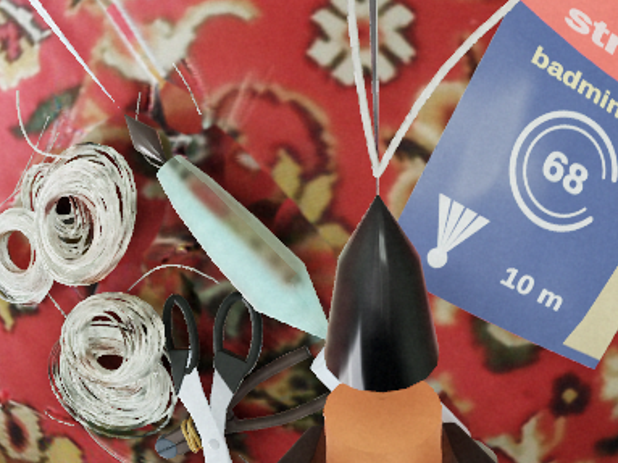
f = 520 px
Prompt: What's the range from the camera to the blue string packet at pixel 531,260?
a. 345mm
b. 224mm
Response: b.

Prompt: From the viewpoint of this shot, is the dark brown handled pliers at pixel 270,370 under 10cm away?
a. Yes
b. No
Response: b.

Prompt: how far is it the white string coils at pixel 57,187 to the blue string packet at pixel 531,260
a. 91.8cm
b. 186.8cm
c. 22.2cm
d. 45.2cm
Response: c.

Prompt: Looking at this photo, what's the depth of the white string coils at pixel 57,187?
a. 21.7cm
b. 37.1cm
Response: a.

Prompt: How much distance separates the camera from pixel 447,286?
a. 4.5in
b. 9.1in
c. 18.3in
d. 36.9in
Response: b.

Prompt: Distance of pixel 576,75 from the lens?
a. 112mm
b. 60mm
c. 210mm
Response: c.

